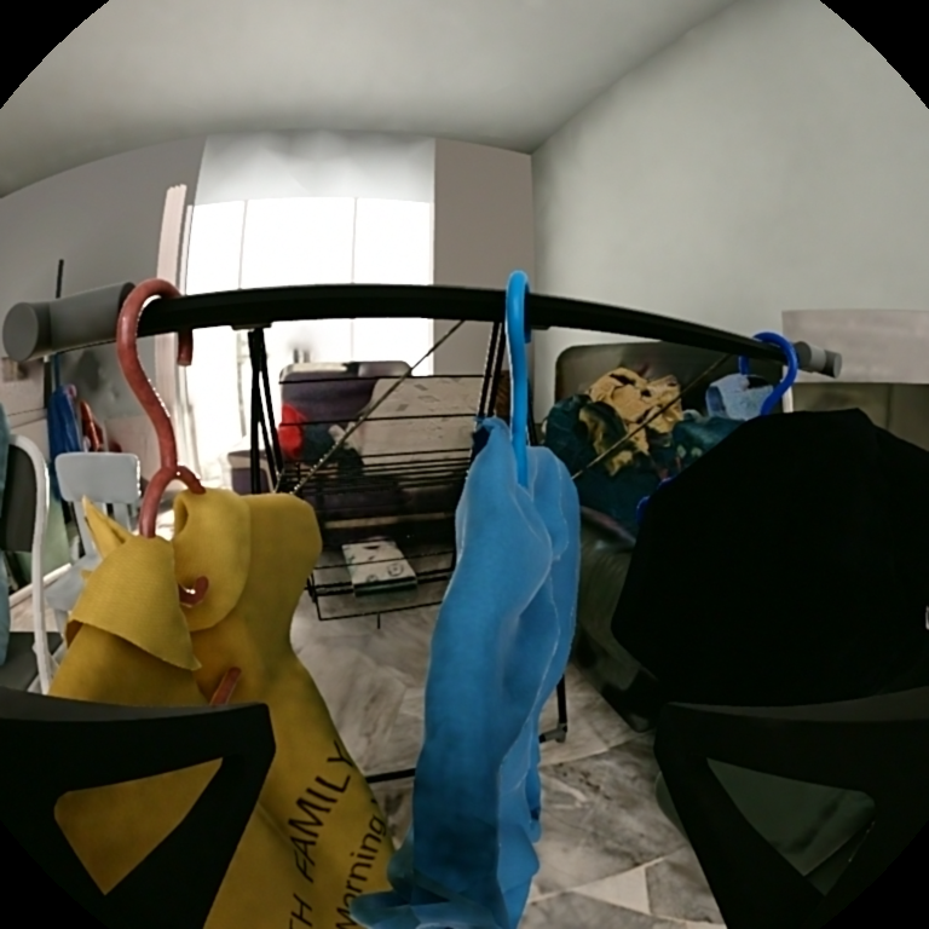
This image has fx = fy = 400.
Determine if the end effector, advanced 0.06 m along its pointing direction, would still be short of the spot at pixel 875,456.

Yes

Determine if the end effector, advanced 0.07 m along its pointing direction, would still be short of the blue hanger hook at 517,357.

Yes

Determine if the end effector, advanced 0.1 m along its pointing direction, would still be short of the black drying rack at 286,306.

No

